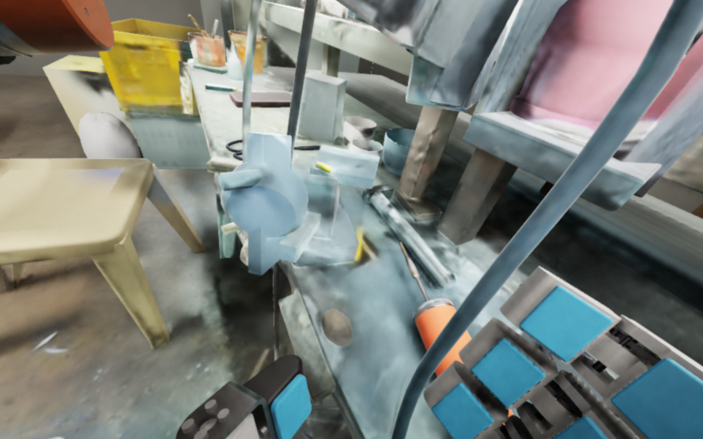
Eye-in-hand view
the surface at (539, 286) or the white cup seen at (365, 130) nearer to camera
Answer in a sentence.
The surface at (539, 286) is the nearer one.
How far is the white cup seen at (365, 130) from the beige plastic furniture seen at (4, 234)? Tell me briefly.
Approximately 728mm.
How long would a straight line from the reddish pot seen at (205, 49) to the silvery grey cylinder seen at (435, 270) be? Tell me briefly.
Straight line: 949mm.
